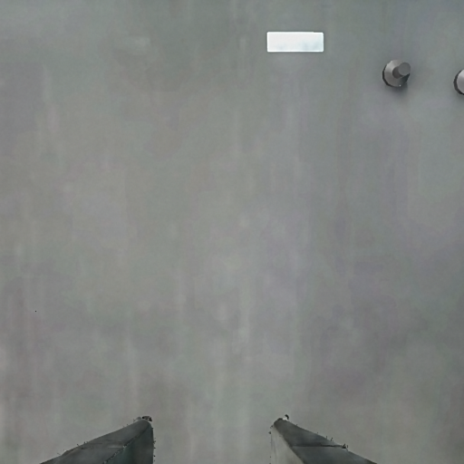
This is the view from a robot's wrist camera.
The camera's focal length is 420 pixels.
Prompt: Give the along-axis distance from the fingertip plane to the flanged peg at column 392, row 72.
Response: Moving straight along its axis, the tool tip reaches the level of the flanged peg at column 392, row 72 after 3.6 cm.

Prompt: Camera-to-point at column 333, row 431 range?
Response: In this image, the depth of the point at column 333, row 431 is roughly 16.0 cm.

Prompt: whats the distance gripper tips -> the point at column 52, row 314
Response: Measured from the fingertips, the point at column 52, row 314 is 7.5 cm away.

Prompt: How far ahead, along the approach direction, is the point at column 204, row 439 from the gripper fingers?
Response: Along the gripper's pointing direction, the point at column 204, row 439 lies ahead of the fingertips by 4.3 cm.

Prompt: How far left or right of the fingertips is the flanged peg at column 392, row 72?
Response: Laterally, the flanged peg at column 392, row 72 lies away from the gripper tips by 5.6 cm to the right.

